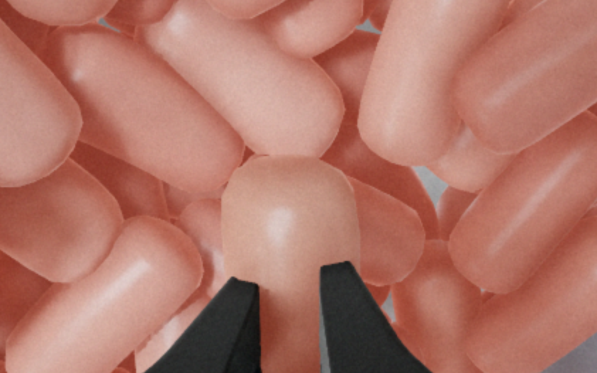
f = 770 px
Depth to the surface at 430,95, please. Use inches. The distance from the camera to the surface at 430,95 is 5.1 inches.
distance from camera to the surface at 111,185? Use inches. The camera sees the surface at 111,185 at a depth of 5.4 inches.
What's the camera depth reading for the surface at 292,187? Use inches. The depth of the surface at 292,187 is 3.8 inches.
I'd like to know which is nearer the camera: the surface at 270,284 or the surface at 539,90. The nearer to the camera, of the surface at 270,284 and the surface at 539,90, is the surface at 270,284.
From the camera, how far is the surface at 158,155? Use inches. The image puts the surface at 158,155 at a depth of 5.1 inches.
